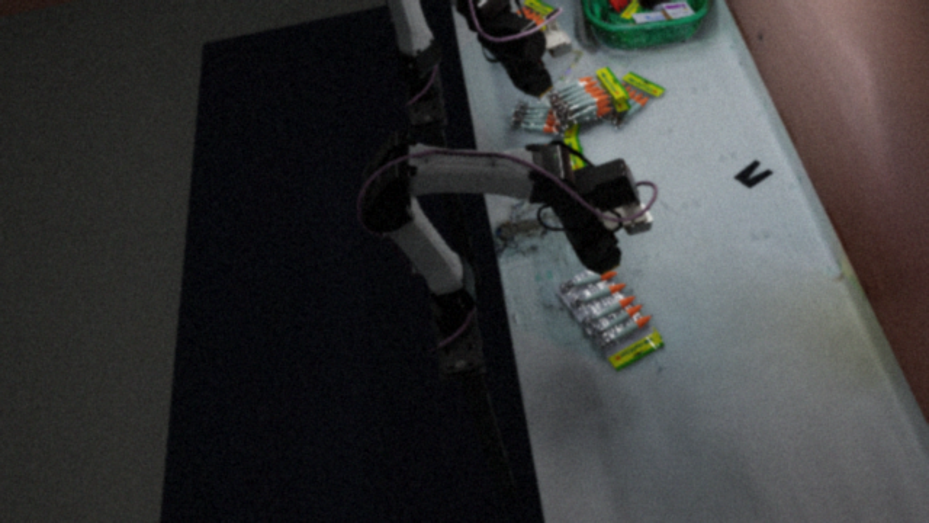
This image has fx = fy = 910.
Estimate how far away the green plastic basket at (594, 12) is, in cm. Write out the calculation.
Real size ~ 23.6 cm
Edge pixels: (591, 25), (699, 25)
Apparent size = 699 - 591 = 108 px
Distance = focal length * real size / apparent size = 910 * 23.6 / 108 = 198.9 cm
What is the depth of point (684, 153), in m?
1.820
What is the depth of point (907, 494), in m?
1.352
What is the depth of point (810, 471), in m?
1.395
